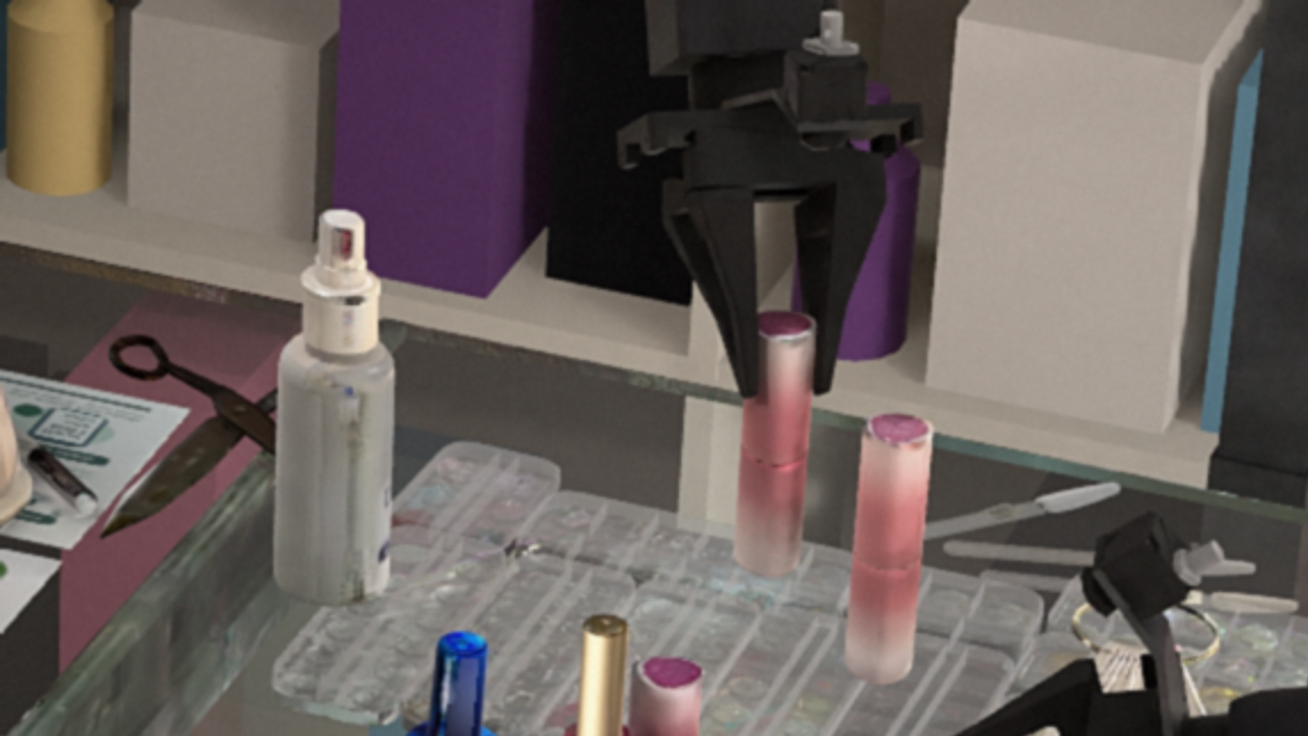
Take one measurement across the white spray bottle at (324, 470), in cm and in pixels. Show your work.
Physical size: about 4.2 cm
Endpoints: (275, 469), (391, 472)
Size in the image = sqrt((391 - 275)^2 + (472 - 469)^2) = 116 px
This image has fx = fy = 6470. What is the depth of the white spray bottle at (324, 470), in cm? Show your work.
Depth = focal length * physical size / size in the image = 6470 * 4.2 / 116 = 234.3 cm
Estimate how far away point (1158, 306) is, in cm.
381.3
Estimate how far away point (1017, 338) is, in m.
3.851
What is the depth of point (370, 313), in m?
2.320
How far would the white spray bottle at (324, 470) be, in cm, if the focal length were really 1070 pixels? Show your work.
Depth = focal length * physical size / size in the image = 1070 * 4.2 / 116 = 38.7 cm
